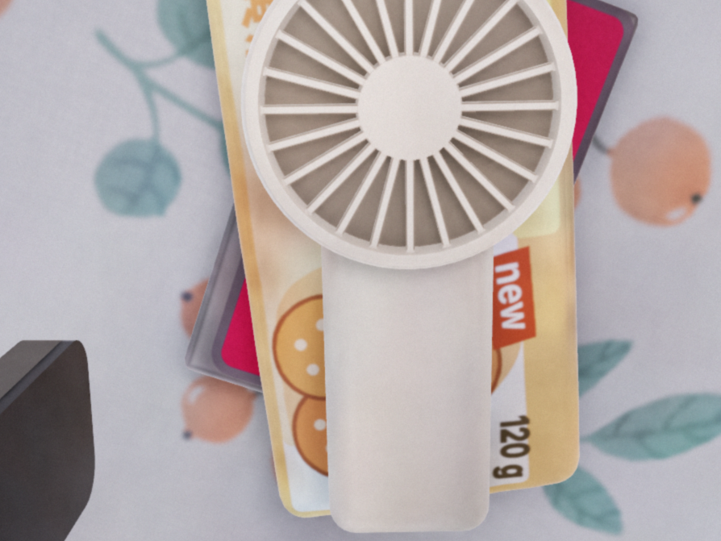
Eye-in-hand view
Of the surface at (285, 401) and the surface at (482, 247), nearest the camera position is the surface at (482, 247).
The segment joining the surface at (462, 409) and the surface at (482, 247) has a length of 3.8 centimetres.
The surface at (522, 89) is at a depth of 16.7 centimetres.
In this image, the depth of the white handheld fan near (453, 147) is roughly 16.7 centimetres.
Depth-wise, of the surface at (462, 409) and the surface at (380, 58), the nearer is the surface at (380, 58).
Looking through the camera, the surface at (451, 255) is about 17.2 centimetres away.
